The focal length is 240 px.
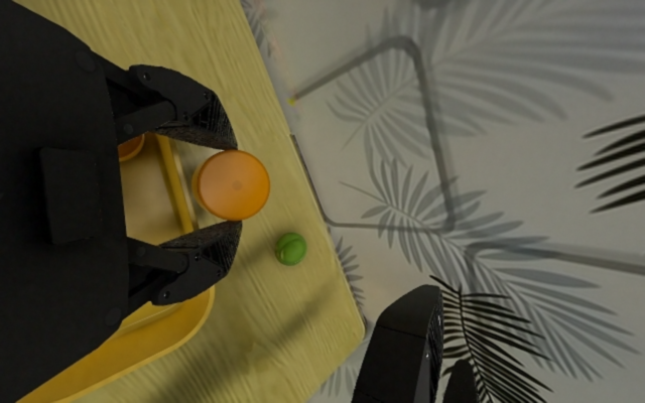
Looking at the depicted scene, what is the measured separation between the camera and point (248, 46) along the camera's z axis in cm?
30.5

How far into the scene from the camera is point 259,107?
12.52 inches

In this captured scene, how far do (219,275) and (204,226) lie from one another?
16.7 centimetres

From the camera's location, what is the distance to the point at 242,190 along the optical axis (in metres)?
0.188

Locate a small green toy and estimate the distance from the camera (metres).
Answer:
[291,253], 0.318 metres

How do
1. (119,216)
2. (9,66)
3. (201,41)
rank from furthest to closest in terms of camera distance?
(201,41)
(119,216)
(9,66)

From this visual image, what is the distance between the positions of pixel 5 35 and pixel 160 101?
61 mm

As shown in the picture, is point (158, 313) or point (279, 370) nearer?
point (158, 313)

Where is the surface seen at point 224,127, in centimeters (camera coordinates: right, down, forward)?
(-6.4, -4.8, 15.8)

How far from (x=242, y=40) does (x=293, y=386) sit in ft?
1.608

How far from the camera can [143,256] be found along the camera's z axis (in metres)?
0.093

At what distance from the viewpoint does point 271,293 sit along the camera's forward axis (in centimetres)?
34.4

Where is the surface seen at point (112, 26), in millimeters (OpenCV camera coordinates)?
(-201, -168, 234)

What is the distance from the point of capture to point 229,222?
0.187 m

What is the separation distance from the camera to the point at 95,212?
61mm

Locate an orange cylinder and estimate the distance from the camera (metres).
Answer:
[227, 192], 0.182 metres

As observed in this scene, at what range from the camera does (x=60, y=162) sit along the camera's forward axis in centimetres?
5.4

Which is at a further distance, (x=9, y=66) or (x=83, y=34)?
(x=83, y=34)

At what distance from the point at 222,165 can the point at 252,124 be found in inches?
6.09
